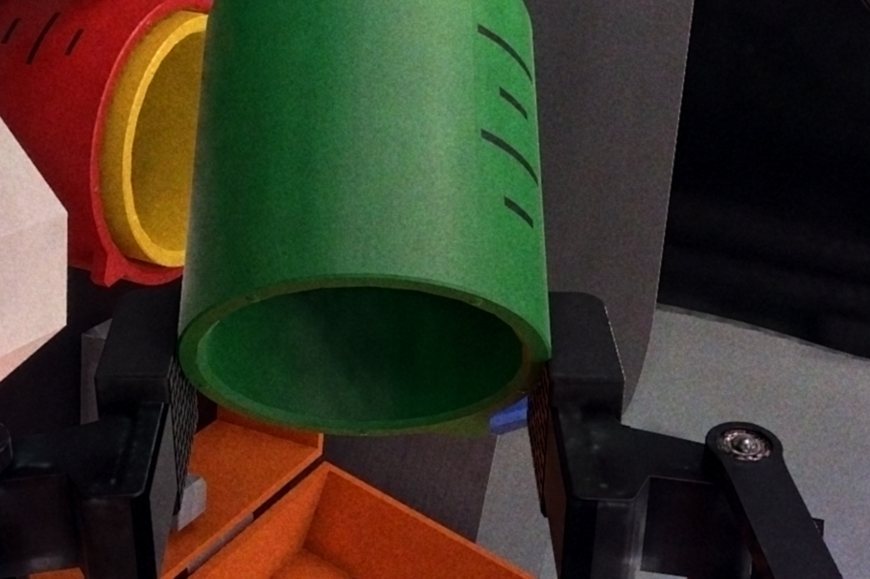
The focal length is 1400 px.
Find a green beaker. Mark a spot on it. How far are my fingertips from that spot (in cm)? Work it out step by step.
Where the fingertips would meet: at (361, 373), depth ≈ 16.1 cm
Green beaker: at (370, 124), depth ≈ 14.1 cm
Forward = object depth − fingertip depth = 14.1 − 16.1 = -2.0 cm
Right of the fingertips ≈ 0.1 cm
Down from the fingertips ≈ -2.7 cm
Total distance = √(forward² + right² + down²) = √((-2.0)² + 0.1² + (-2.7)²) = 3.4 cm
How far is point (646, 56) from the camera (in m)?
0.79
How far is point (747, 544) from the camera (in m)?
0.12
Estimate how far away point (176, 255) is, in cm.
26.5
